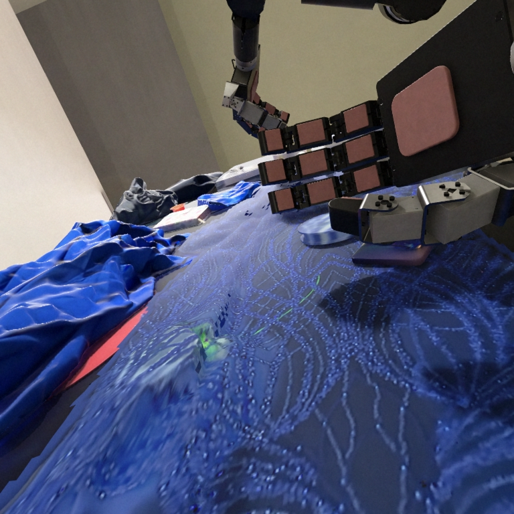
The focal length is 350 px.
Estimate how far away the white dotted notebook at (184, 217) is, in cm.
100.3
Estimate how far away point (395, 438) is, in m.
0.209
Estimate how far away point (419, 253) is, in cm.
38.0
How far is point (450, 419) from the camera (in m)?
0.208
